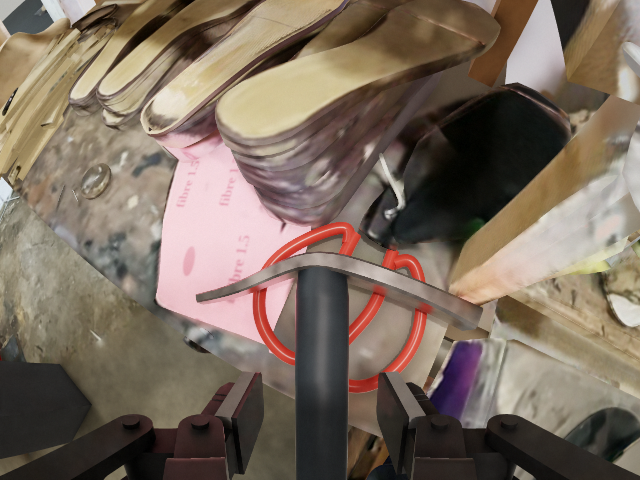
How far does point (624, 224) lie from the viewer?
65 mm

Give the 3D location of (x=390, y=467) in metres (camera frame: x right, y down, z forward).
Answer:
(0.051, 0.167, 0.186)

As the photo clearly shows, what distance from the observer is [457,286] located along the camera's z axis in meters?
0.185

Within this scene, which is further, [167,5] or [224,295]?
[167,5]

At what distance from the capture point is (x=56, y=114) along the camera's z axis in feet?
0.858

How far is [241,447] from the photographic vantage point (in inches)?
3.02

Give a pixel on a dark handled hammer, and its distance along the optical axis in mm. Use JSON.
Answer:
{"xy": [318, 325], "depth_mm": 165}

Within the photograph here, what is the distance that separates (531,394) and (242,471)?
0.684ft

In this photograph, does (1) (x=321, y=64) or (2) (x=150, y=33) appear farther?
(2) (x=150, y=33)

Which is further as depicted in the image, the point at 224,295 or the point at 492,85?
the point at 492,85

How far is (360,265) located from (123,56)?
0.347 meters

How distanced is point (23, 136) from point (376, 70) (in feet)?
1.243

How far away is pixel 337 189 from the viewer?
190 mm

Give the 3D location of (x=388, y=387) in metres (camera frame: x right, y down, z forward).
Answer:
(0.023, 0.049, 0.096)

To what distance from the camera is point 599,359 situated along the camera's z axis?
1.298 feet

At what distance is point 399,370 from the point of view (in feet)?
0.600

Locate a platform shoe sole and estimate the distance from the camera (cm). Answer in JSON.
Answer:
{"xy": [261, 33], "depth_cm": 22.3}

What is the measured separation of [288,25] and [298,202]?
16.5 centimetres

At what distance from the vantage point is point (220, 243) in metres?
0.216

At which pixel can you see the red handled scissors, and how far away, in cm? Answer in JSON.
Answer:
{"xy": [380, 224], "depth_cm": 21.1}
